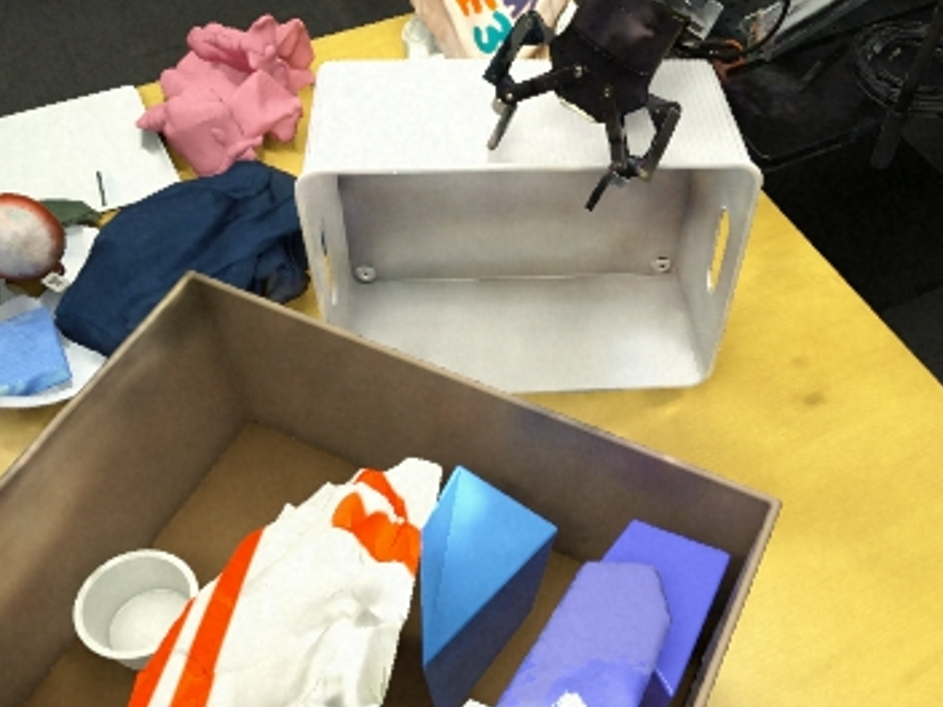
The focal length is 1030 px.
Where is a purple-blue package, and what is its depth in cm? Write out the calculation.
Location: (614, 606)
Opposite edges: (551, 618), (675, 695)
Size in pixels = √((675 - 551)² + (695 - 618)²) = 146 px
Real size ≈ 9.0 cm
Distance = focal length · real size / size in pixels = 1030 · 9.0 / 146 = 63.5 cm
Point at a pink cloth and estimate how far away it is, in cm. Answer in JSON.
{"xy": [266, 73], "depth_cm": 120.7}
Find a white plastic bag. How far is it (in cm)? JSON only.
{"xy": [298, 577], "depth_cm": 69.5}
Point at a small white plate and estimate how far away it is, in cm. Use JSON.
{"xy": [84, 357], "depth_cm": 102.5}
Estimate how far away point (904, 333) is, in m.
2.13
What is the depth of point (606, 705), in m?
0.60
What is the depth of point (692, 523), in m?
0.76
